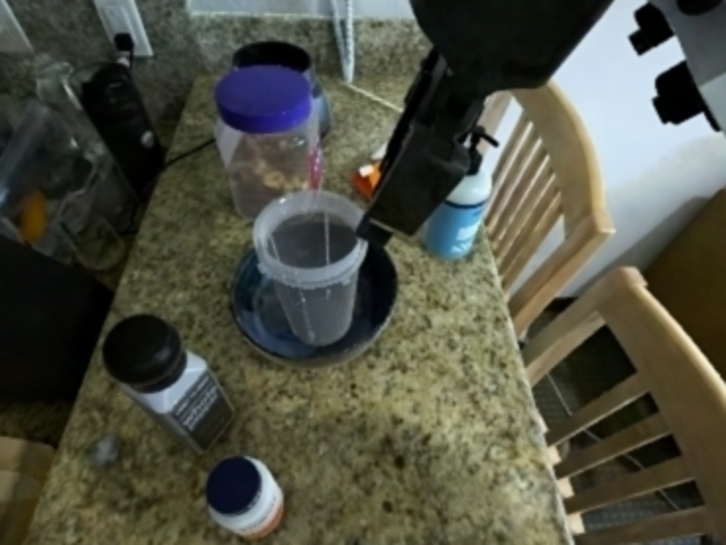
Which of the surface at <363, 481> and the white bottle at <262, 512> is the camera farther from? Use a full sentence. -> Between the surface at <363, 481> and the white bottle at <262, 512>, the object deeper in the scene is the surface at <363, 481>.
Along the viewing direction, how far away is the clear plastic cup at <319, 264>? Use a full sentence. -> The distance between the lens and the clear plastic cup at <319, 264> is 49.4cm.
Checking: how far is the wooden chair at <721, 463> from my camera right now? Use a full sentence. -> In camera coordinates, the wooden chair at <721, 463> has a depth of 38.9cm.
Tell me how far it is between the white bottle at <262, 512> and the wooden chair at <721, 463>. Use a full sentence. -> The distance from the white bottle at <262, 512> to the wooden chair at <721, 463> is 41.3cm.
